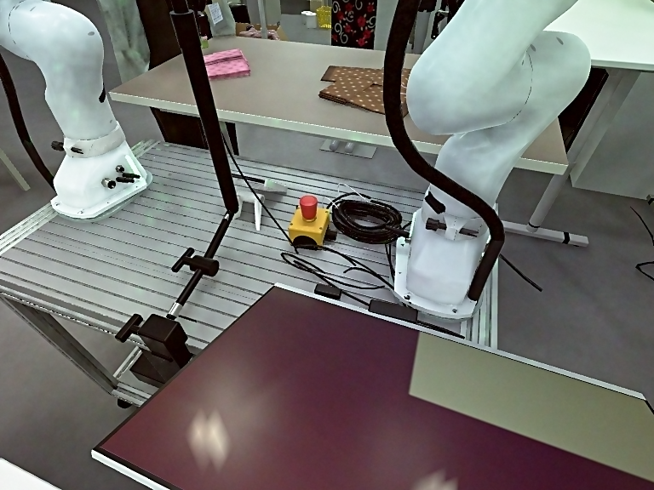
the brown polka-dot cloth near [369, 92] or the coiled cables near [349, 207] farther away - the brown polka-dot cloth
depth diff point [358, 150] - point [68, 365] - 1081 mm
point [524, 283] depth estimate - 1628 mm
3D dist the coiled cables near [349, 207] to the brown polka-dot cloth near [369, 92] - 385 mm
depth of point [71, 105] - 714 mm
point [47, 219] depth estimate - 821 mm
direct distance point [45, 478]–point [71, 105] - 1155 mm
